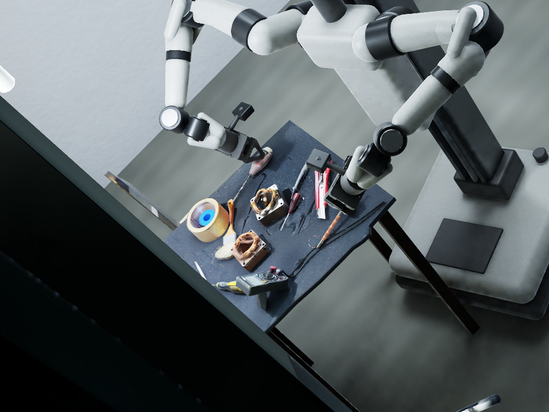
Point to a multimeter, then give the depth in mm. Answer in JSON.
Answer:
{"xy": [257, 286], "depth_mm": 2454}

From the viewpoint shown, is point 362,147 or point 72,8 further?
point 72,8

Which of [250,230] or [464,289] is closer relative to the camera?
[250,230]

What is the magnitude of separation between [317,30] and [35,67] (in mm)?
1785

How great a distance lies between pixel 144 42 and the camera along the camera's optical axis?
4.11 m

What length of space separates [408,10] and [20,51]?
6.396 feet

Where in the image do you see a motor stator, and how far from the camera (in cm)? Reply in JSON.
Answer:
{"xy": [253, 245], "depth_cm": 259.2}

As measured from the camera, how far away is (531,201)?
298.6cm

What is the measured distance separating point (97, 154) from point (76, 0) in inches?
25.81

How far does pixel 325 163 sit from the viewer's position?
2215mm

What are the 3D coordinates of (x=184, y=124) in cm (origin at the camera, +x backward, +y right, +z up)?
(-263.6, -22.6, 20.6)

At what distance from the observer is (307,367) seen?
273.7cm

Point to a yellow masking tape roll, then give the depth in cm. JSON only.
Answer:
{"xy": [214, 231], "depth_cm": 272.2}

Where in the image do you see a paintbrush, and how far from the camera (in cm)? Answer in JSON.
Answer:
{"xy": [226, 252], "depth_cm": 267.8}

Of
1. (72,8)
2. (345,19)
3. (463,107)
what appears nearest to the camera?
(345,19)

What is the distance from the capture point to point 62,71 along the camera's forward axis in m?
3.98

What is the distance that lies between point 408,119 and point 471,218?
40.93 inches

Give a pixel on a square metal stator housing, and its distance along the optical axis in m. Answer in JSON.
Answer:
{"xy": [262, 203], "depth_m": 2.696}

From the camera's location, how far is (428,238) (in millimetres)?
3100

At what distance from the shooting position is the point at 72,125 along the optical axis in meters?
4.11

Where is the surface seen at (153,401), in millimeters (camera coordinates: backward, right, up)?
(-1708, -197, -319)

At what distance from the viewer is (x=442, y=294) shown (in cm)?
289.8
